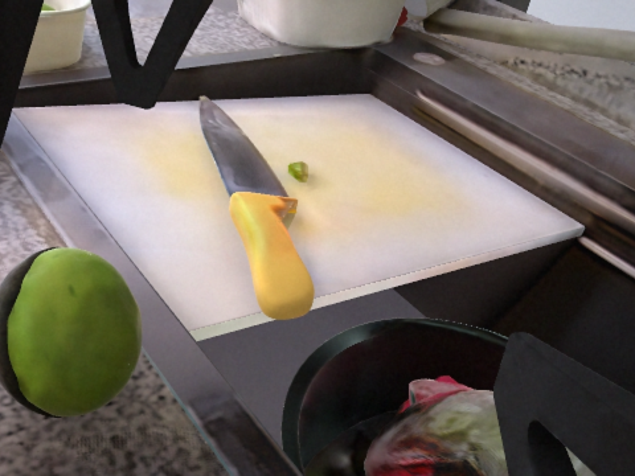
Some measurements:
Which is nearer in depth, the chef knife at (245,175) or the green fruit at (52,337)?
Answer:
The green fruit
Quick check: width of the green fruit at (52,337)?
Answer:
4.9cm
What's the z-distance of the white cutting board at (368,163) from the camera?
Answer:
56.5cm
